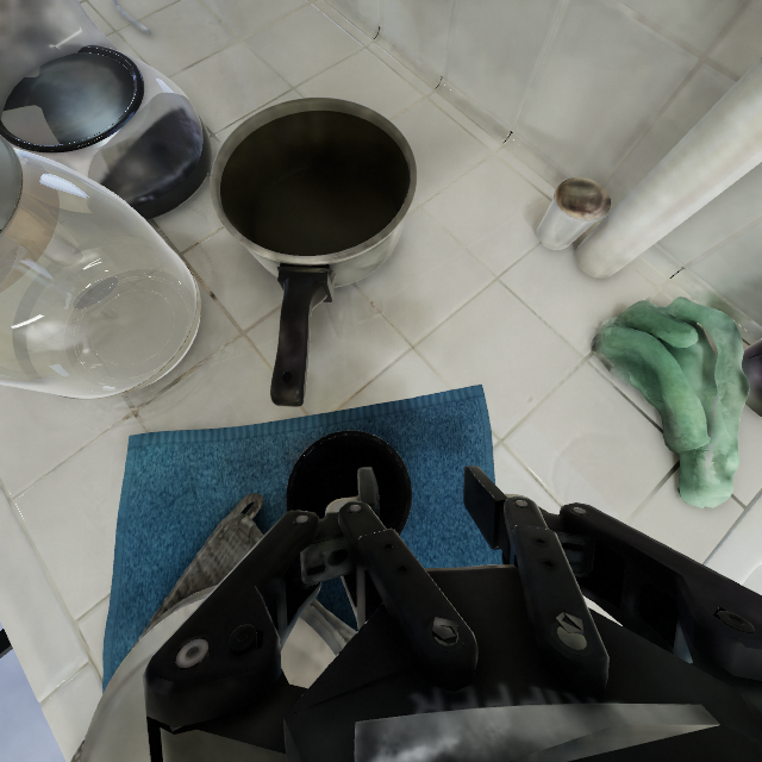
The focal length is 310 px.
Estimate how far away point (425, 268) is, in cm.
30.6
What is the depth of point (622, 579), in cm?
10.1
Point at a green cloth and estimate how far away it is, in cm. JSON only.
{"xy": [710, 412], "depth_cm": 24.8}
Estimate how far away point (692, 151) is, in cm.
19.5
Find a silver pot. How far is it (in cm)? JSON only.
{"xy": [324, 160], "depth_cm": 32.9}
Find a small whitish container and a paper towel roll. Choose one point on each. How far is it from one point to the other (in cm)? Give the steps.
Small whitish container: at (557, 228), depth ≈ 28.6 cm
Paper towel roll: at (719, 132), depth ≈ 18.0 cm
Offset in the image plane ≈ 3.4 cm
Depth offset = 28.6 - 18.0 = 10.6 cm
Distance = √(offset in the image plane² + depth offset²) = √(3.4² + 10.6²) = 11.1 cm
